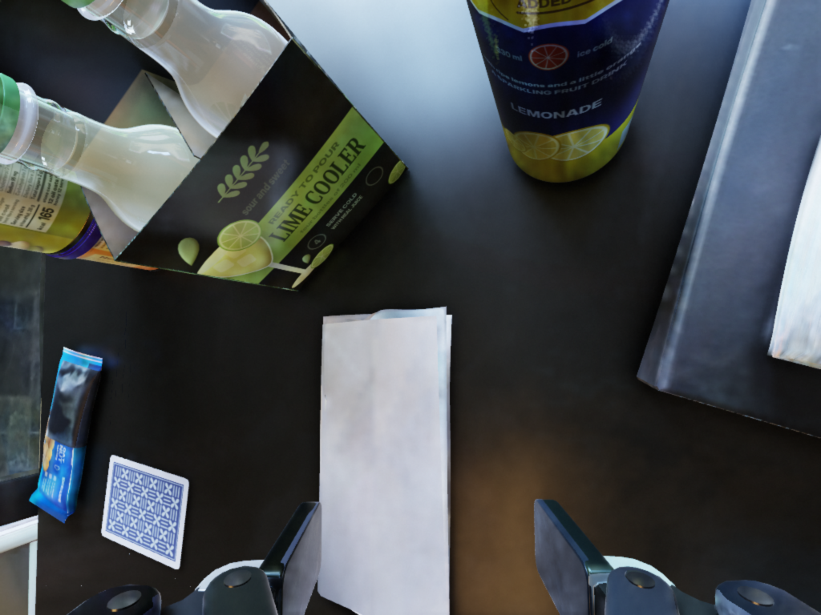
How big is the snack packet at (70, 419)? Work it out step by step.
Real size ≈ 13.2 cm
Opposite edges: (50, 514), (85, 354)
Apparent size = √((85 − 50)² + (514 − 354)²) = 164 px
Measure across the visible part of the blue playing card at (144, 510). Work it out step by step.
Real size ≈ 6.4 cm
Opposite edges: (140, 553), (150, 466)
Apparent size = √((150 − 140)² + (553 − 466)²) = 88 px
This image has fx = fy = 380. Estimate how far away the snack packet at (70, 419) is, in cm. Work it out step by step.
Distance = focal length × real size / apparent size = 380 × 13.2 / 164 = 30.6 cm
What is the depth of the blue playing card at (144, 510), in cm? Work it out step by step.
Distance = focal length × real size / apparent size = 380 × 6.4 / 88 = 27.6 cm
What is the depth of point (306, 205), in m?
0.192
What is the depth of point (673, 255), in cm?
17.6
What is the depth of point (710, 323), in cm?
13.9
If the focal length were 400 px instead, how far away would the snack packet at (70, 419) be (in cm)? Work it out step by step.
Distance = focal length × real size / apparent size = 400 × 13.2 / 164 = 32.2 cm
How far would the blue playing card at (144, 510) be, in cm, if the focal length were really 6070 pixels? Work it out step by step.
Distance = focal length × real size / apparent size = 6070 × 6.4 / 88 = 441.5 cm
